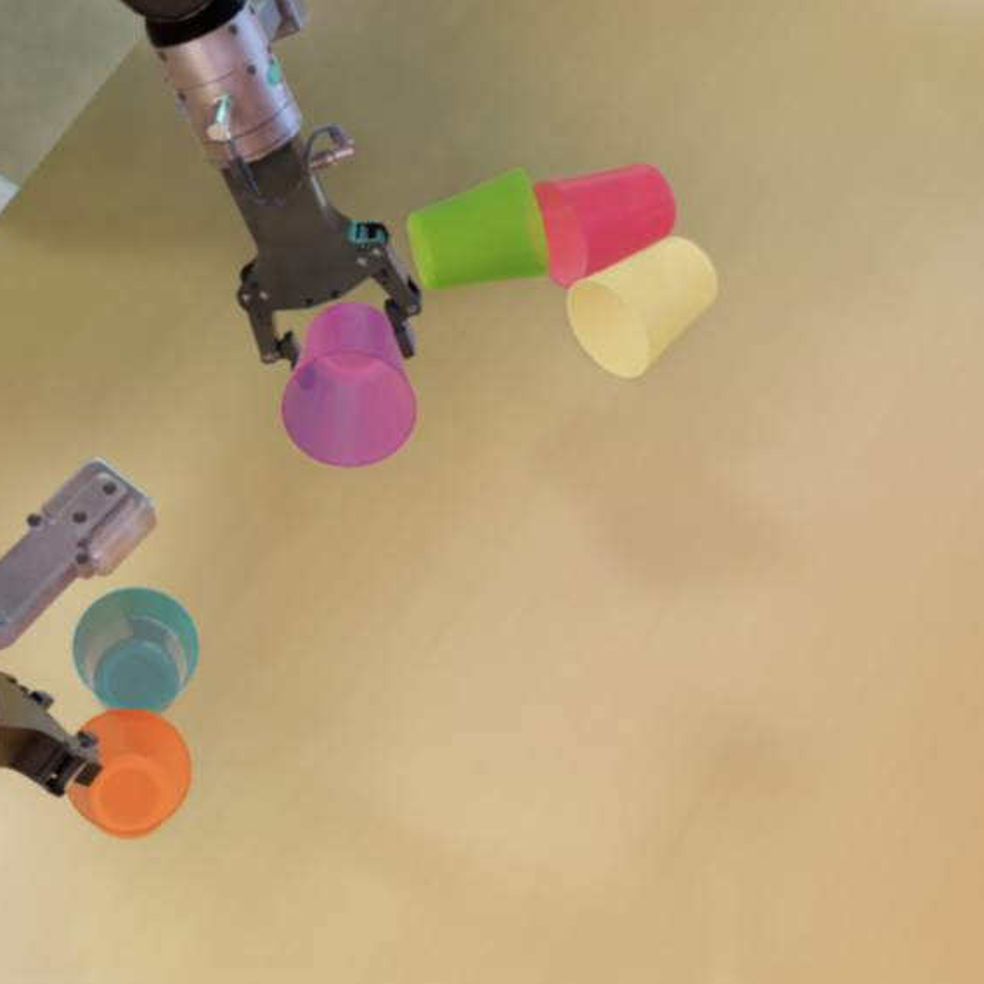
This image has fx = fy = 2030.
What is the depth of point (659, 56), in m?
1.451
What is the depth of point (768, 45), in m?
1.461
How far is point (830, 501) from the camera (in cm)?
135.6
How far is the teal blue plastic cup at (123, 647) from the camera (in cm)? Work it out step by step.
Real span ≈ 7.5 cm
Endpoints: (73, 643), (197, 655)
Apparent span = √((197 − 73)² + (655 − 643)²) = 125 px
Depth = focal length × real span / apparent span = 2030 × 7.5 / 125 = 121.8 cm
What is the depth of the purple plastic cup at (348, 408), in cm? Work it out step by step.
Real span ≈ 9.4 cm
Endpoints: (318, 313), (366, 465)
Apparent span = √((366 − 318)² + (465 − 313)²) = 159 px
Depth = focal length × real span / apparent span = 2030 × 9.4 / 159 = 120.0 cm
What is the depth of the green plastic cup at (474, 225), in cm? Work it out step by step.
Real span ≈ 6.2 cm
Endpoints: (466, 190), (488, 282)
Apparent span = √((488 − 466)² + (282 − 190)²) = 95 px
Depth = focal length × real span / apparent span = 2030 × 6.2 / 95 = 132.5 cm
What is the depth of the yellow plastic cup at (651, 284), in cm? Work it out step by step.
Real span ≈ 10.1 cm
Endpoints: (585, 351), (694, 242)
Apparent span = √((694 − 585)² + (351 − 242)²) = 154 px
Depth = focal length × real span / apparent span = 2030 × 10.1 / 154 = 133.1 cm
